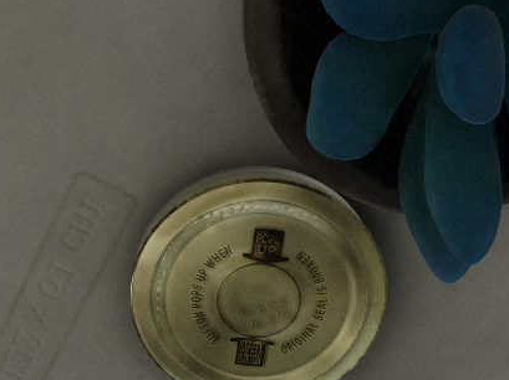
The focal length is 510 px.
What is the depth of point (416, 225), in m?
0.063
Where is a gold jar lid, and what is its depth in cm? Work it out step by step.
Pixel: (263, 329)
Edges: (129, 286), (387, 286)
Apparent size = 387 - 129 = 258 px
Physical size ≈ 6.5 cm
Distance from the camera = focal length · physical size / apparent size = 510 · 6.5 / 258 = 12.8 cm
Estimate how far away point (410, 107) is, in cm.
7.7
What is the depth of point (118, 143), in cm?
13.0
